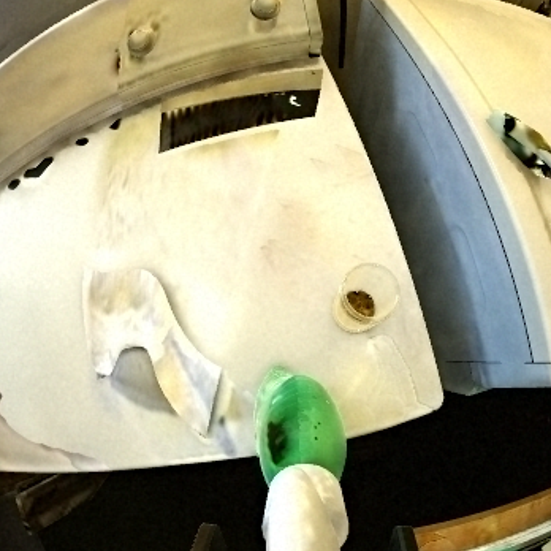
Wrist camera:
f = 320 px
Which has the larger depth value, the scrub brush located at (509, 129) or the green spray bottle located at (319, 428)? Reply in plain English.
The scrub brush, I'd say.
Roughly how much farther back than the clear cylindrical container located at (387, 298) is point (205, 368)? Reply in plain English.
6.0 cm behind.
Could you check which is nearer to the camera, the white appliance located at (507, 376) or point (334, 547)? Reply in plain English.
Point (334, 547), I think.
